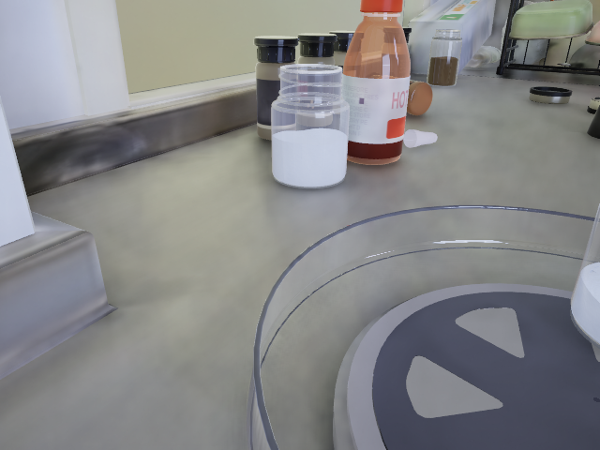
The round jar lid near (534, 96) sits 0.686 meters from the camera.
In this photo, of the black metal rack near (512, 9) and the point at (161, 191), the one closer to the camera is the point at (161, 191).
The offset in depth of the green plastic dish near (564, 22) relative to the point at (348, 200) is 0.544 meters.
